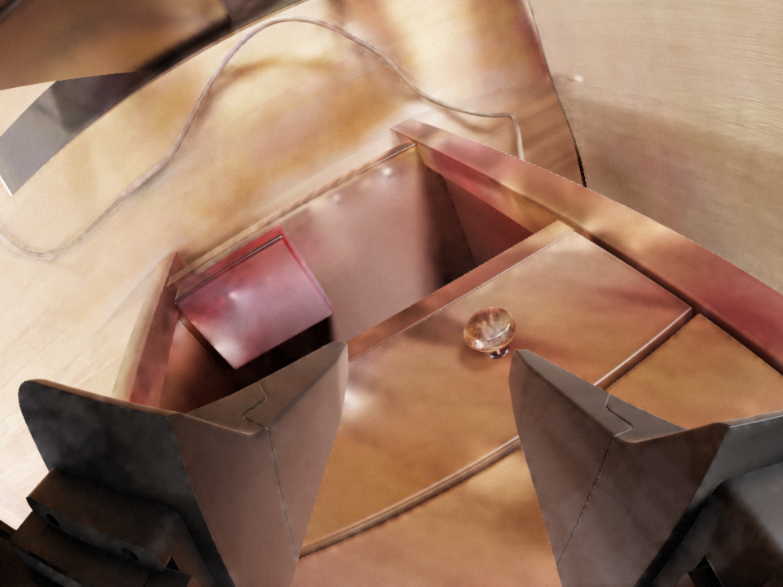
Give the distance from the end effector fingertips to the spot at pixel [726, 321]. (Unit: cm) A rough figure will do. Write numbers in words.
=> Fifteen centimetres
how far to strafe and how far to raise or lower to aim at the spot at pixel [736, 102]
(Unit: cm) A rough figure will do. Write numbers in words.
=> Thirty-three centimetres to the right, fourteen centimetres up
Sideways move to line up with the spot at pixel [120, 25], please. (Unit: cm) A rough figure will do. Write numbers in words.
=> Sixteen centimetres to the left
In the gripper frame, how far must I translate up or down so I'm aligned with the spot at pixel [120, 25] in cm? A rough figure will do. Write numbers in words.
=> Fourteen centimetres up
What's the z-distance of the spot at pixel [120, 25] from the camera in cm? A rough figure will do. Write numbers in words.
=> Fifteen centimetres
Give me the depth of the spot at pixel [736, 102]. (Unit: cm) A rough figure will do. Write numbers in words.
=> Thirty-two centimetres
